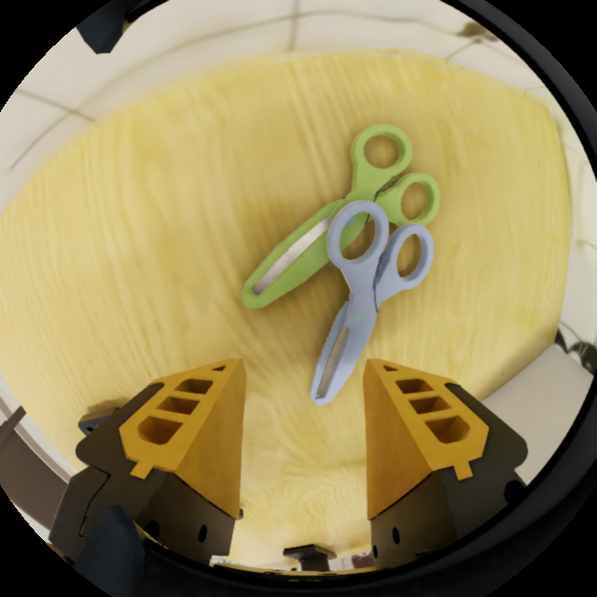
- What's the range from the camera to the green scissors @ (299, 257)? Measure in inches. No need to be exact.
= 5
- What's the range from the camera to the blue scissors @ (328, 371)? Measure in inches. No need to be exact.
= 6
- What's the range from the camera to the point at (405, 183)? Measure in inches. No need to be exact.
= 4
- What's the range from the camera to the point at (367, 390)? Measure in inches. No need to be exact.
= 3
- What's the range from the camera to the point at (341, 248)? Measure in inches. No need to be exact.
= 5
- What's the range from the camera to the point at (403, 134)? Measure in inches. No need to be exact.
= 4
